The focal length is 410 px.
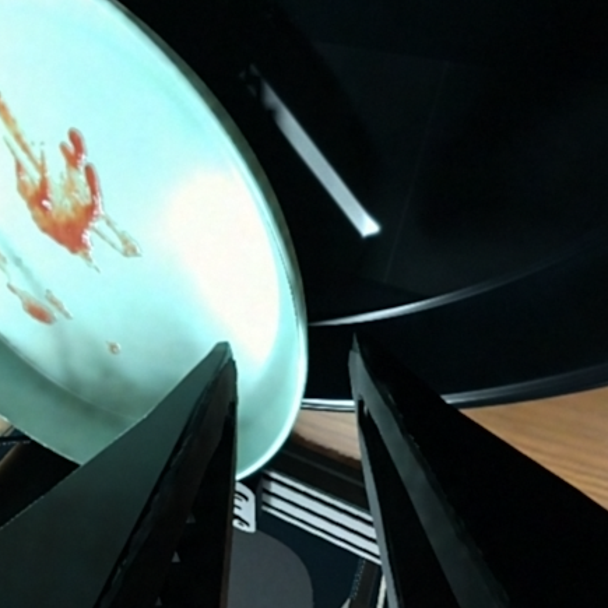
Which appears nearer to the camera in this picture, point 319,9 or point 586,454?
point 319,9

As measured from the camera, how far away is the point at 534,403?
0.459 feet

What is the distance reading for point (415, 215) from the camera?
0.334 feet

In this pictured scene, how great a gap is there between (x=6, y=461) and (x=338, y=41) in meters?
0.237

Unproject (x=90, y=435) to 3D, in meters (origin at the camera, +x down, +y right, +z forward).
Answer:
(0.056, -0.095, 0.186)

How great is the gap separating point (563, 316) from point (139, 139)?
0.368 feet

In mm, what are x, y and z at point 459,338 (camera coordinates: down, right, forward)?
(8, 41, 114)

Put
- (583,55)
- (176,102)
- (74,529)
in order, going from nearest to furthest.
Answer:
(74,529) < (583,55) < (176,102)

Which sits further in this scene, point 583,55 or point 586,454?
point 586,454

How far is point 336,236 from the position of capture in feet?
0.377

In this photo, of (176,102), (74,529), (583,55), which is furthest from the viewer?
(176,102)

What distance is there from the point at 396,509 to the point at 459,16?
0.089m

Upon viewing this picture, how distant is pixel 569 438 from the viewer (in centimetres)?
14.6

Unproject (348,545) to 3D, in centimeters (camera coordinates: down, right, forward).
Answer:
(12.8, 2.3, 24.4)

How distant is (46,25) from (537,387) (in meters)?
0.147

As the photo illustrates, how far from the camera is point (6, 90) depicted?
0.356ft

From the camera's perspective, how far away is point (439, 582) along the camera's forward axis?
75mm

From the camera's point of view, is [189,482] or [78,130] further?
[78,130]

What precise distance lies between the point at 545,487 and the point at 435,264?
7.2 cm

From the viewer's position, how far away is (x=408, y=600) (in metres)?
0.074

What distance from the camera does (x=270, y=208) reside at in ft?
0.271

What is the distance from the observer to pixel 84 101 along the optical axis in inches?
4.05

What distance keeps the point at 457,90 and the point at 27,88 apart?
4.45 inches
